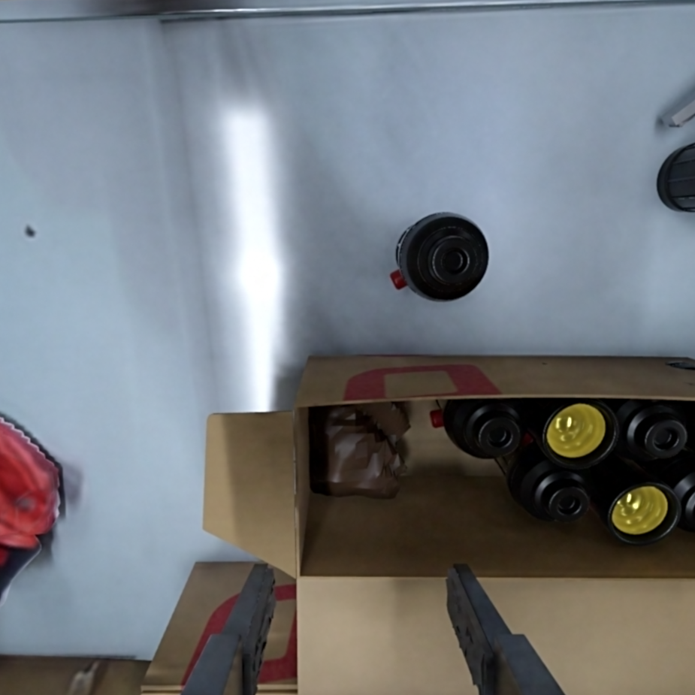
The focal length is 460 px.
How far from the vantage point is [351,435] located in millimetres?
246

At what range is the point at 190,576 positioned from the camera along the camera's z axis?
0.29 m

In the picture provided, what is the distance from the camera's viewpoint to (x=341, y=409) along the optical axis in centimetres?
24.5

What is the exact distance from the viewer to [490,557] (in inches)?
8.47

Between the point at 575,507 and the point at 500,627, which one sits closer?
the point at 500,627

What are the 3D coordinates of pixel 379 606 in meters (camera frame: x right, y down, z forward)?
(0.014, 0.114, 0.204)

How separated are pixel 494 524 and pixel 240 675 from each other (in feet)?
0.55

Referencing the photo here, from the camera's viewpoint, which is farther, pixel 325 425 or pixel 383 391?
pixel 325 425

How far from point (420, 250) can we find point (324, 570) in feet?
0.48

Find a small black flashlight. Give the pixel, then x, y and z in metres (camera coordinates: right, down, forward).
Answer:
(439, 267), at (0.038, -0.033, 0.189)

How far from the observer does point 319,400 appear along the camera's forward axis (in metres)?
0.19

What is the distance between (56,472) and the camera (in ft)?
0.92

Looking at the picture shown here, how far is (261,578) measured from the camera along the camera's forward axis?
14.1 centimetres

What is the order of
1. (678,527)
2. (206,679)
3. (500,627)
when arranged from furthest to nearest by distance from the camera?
(678,527) → (500,627) → (206,679)

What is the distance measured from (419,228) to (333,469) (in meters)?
0.13

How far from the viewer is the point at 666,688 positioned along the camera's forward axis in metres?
0.21

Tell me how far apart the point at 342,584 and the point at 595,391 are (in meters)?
0.14

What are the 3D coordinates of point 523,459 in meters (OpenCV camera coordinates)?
(0.087, 0.056, 0.231)
